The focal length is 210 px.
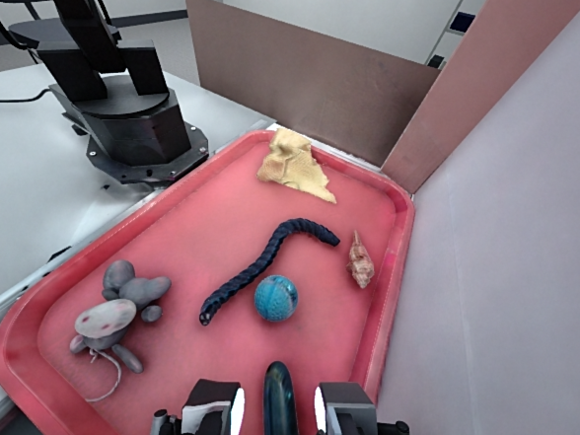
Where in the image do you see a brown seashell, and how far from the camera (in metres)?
(364,263), 0.224 metres

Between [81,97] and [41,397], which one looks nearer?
[41,397]

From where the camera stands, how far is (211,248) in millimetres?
242

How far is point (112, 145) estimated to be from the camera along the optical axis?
9.67 inches

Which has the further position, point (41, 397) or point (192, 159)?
point (192, 159)

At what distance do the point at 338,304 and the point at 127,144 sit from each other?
1.011 ft

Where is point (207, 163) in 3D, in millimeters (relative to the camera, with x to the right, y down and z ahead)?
(-122, -81, 304)

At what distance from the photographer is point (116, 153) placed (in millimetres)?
256

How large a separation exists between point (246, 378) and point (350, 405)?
103 millimetres

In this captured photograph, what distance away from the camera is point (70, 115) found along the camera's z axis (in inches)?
12.35

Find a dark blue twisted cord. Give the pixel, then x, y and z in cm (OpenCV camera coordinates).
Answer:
(216,300), at (-6.8, 7.6, 19.1)

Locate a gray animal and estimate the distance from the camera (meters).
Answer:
(121, 301), 0.165 meters

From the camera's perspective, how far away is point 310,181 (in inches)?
13.10

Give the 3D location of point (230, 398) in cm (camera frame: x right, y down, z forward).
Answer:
(-3.2, 9.8, 11.3)

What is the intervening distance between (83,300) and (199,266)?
10.5 centimetres

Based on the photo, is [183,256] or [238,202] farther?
[238,202]

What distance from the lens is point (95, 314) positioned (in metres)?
0.152

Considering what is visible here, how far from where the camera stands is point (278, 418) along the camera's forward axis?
14.8 centimetres

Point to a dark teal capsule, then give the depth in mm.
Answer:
(279, 394), 156 mm

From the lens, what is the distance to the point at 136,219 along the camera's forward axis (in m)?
0.234

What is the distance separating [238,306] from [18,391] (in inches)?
6.22

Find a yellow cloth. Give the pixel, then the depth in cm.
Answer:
[296,162], 32.7 cm

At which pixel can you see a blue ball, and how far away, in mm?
(267, 294), 184 mm
